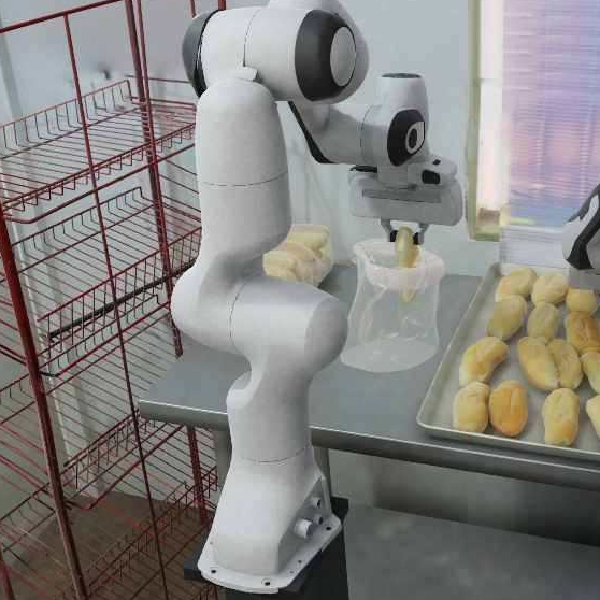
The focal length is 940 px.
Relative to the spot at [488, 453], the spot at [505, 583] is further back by 63 cm.
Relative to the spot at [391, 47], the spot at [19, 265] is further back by 60 cm.
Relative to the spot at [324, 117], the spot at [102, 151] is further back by 94 cm.
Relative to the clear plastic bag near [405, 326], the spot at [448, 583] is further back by 44 cm.
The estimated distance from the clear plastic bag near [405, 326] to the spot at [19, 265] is 135 cm.
